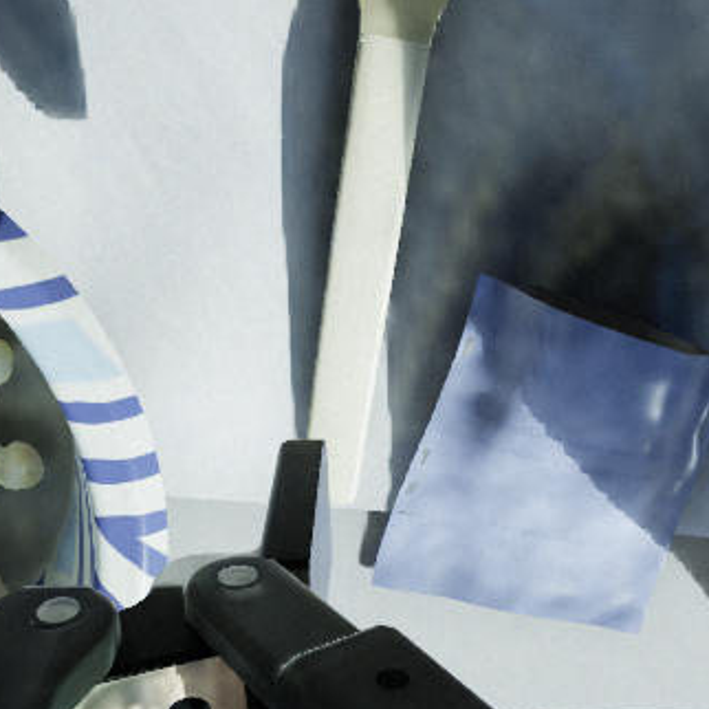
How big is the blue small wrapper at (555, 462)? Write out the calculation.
Real span ≈ 6.7 cm
Endpoints: (502, 609), (612, 310)
Span in the image = √((612 − 502)² + (609 − 310)²) = 319 px
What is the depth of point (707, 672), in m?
0.235
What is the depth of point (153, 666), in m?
0.113
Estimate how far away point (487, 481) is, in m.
0.201
